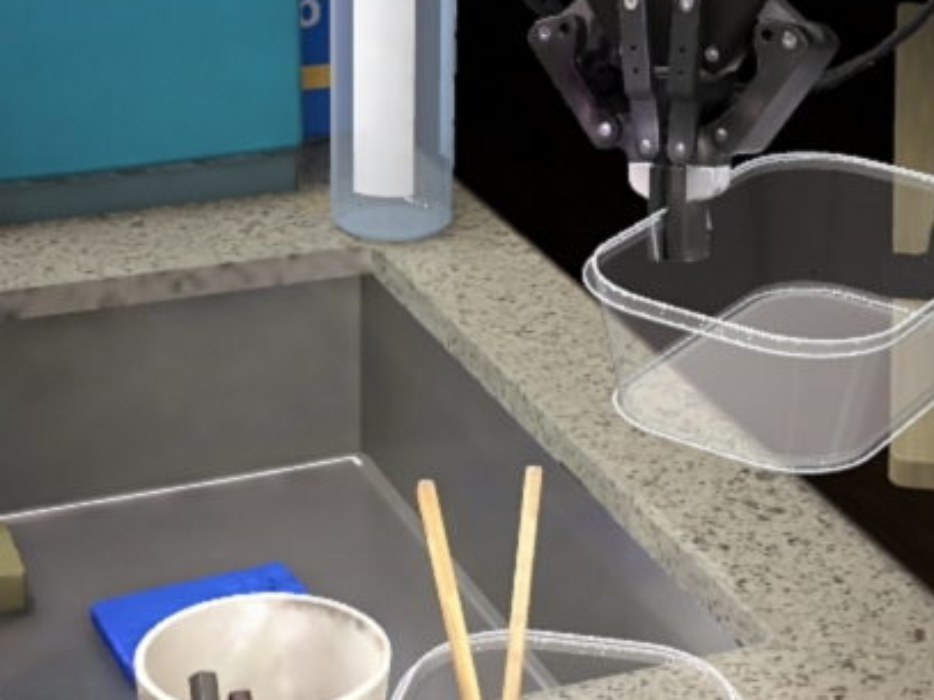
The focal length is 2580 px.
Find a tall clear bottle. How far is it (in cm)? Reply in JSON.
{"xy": [377, 148], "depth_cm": 153.3}
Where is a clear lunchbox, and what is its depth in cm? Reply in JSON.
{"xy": [824, 368], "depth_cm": 91.9}
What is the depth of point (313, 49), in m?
1.70
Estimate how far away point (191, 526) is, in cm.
154.4
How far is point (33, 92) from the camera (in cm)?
152.6
